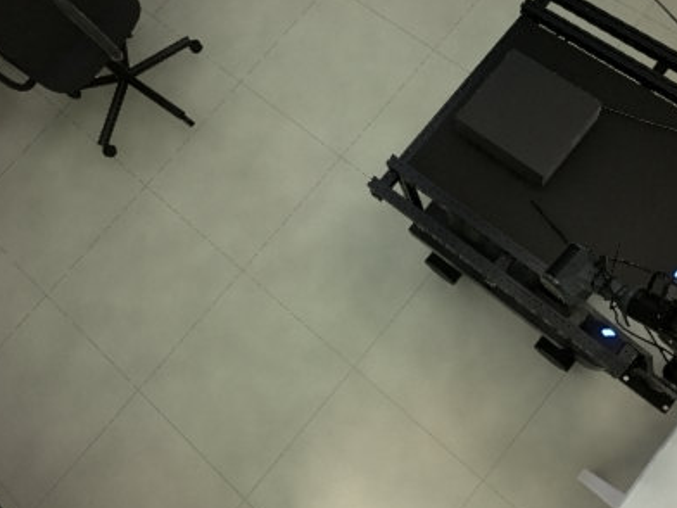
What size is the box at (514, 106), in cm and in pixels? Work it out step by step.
Physical size ≈ 26.8 cm
Opposite edges: (481, 84), (573, 146)
Size in the image = √((573 - 481)² + (146 - 84)²) = 111 px
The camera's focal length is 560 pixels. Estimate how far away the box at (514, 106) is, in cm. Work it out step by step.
Distance = focal length · physical size / size in the image = 560 · 26.8 / 111 = 135.2 cm
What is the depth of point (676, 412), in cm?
187.0
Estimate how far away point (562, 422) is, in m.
1.911
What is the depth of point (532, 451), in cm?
190.1
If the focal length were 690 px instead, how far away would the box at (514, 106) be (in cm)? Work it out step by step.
Distance = focal length · physical size / size in the image = 690 · 26.8 / 111 = 166.6 cm
